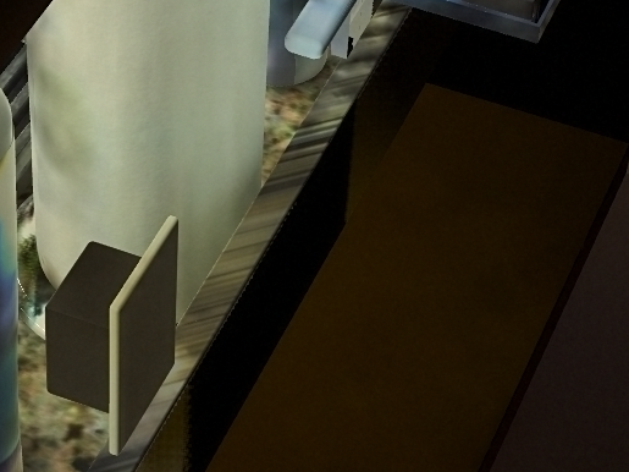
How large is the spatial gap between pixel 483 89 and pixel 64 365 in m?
1.73

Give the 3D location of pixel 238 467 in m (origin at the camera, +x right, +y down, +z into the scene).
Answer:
(-0.077, 0.234, 2.492)

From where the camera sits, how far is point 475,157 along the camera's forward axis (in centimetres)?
284.9

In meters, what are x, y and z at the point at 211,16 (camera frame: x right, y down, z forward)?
(-0.056, -0.120, 1.343)

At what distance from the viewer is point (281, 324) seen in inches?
59.83

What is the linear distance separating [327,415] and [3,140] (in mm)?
1365

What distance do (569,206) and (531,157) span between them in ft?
0.29

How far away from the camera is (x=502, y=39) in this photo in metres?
2.88

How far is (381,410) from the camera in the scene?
2.56 m

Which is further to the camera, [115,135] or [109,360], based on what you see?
[115,135]

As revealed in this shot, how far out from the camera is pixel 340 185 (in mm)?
1557

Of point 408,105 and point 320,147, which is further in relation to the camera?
point 408,105

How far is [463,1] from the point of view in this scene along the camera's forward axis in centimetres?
145.2

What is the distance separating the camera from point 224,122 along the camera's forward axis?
1407mm

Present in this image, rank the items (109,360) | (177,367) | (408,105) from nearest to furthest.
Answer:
1. (109,360)
2. (177,367)
3. (408,105)

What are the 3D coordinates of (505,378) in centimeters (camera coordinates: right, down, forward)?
(20.1, 15.0, 260.2)

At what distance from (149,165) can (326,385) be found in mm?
1193

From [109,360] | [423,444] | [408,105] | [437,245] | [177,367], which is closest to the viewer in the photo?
[109,360]

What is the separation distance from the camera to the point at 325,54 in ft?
5.59

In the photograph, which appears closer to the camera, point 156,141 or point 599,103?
point 156,141

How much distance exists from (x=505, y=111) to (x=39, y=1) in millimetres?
1952

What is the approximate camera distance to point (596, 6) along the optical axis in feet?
9.17

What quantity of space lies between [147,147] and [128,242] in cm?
7.8
